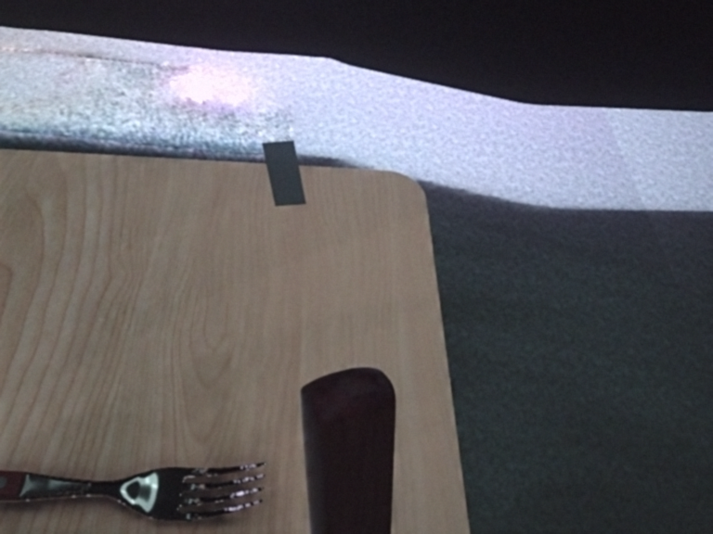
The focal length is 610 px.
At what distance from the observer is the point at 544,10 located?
1.085 m

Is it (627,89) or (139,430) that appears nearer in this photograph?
(139,430)

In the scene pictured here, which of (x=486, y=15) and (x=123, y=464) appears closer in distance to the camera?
(x=123, y=464)

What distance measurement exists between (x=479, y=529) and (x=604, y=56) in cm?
87.1

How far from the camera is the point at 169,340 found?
32.5 cm

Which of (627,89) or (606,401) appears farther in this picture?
(627,89)

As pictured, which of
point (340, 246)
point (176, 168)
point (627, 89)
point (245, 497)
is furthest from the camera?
point (627, 89)

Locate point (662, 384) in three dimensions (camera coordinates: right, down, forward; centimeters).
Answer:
(52.8, 20.3, 105.4)

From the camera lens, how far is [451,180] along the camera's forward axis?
4.323 feet

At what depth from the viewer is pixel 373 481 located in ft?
0.343

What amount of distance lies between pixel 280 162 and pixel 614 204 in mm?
1094

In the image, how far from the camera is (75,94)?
1365mm

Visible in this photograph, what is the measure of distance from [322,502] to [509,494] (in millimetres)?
890

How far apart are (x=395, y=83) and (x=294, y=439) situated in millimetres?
1334

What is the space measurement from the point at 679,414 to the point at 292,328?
3.010ft

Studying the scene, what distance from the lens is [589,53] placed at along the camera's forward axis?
114.2cm

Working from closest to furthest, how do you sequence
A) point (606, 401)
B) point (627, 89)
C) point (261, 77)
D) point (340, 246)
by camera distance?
1. point (340, 246)
2. point (606, 401)
3. point (627, 89)
4. point (261, 77)

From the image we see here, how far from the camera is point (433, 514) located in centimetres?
28.3

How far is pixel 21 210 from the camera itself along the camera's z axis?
0.370 meters

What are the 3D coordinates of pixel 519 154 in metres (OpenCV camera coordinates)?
(0.372, -0.257, 1.394)

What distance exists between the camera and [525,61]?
1162 millimetres

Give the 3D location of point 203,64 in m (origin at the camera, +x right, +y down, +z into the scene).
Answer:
(-0.370, -0.492, 1.481)

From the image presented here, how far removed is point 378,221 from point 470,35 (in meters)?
0.882
